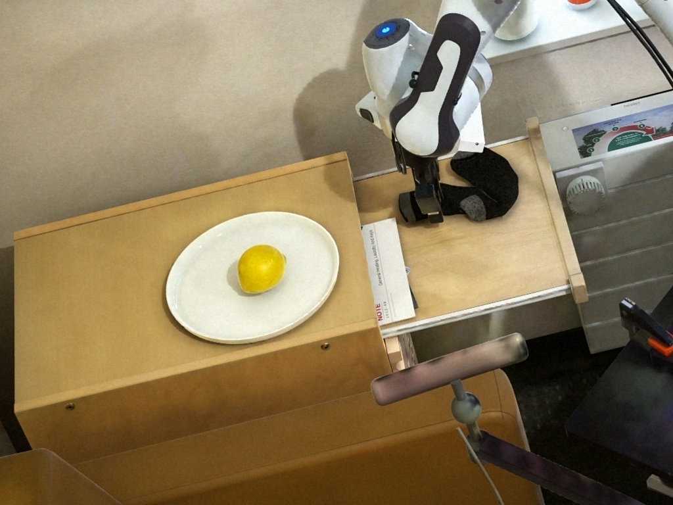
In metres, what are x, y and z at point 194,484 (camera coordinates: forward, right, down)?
(2.914, -0.197, 0.323)

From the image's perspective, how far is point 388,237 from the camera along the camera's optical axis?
3.17 metres

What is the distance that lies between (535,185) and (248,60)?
1.600 ft

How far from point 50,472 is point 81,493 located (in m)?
0.06

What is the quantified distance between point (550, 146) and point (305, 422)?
2.320ft

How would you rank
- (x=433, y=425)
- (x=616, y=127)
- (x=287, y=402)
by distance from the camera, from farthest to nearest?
1. (x=616, y=127)
2. (x=287, y=402)
3. (x=433, y=425)

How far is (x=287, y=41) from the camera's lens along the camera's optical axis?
324.6 centimetres

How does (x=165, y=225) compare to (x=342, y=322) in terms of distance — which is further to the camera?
(x=165, y=225)

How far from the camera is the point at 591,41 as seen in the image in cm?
331.9

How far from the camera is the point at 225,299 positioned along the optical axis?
10.150ft

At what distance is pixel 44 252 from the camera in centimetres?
326.6

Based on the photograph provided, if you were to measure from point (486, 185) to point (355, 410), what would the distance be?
1.518 feet

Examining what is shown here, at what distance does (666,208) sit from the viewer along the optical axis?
11.174 ft

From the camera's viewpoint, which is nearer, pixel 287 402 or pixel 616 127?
pixel 287 402

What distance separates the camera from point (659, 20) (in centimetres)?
251.9

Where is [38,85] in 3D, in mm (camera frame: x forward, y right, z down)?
(3247, -463, -260)

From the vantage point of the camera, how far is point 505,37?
330.0 centimetres
